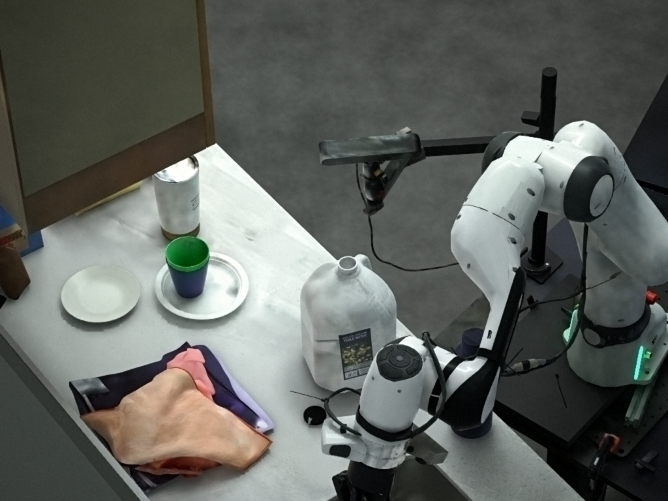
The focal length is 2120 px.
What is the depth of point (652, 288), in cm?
402.4
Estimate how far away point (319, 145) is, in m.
3.598
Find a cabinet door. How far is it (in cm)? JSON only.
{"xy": [207, 78], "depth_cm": 331.7}
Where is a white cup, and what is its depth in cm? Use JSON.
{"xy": [181, 201], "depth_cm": 388.2}
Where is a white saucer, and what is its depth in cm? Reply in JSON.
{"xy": [92, 301], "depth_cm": 385.7}
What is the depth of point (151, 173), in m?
3.366
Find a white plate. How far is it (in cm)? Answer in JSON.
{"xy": [220, 275], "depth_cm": 390.1}
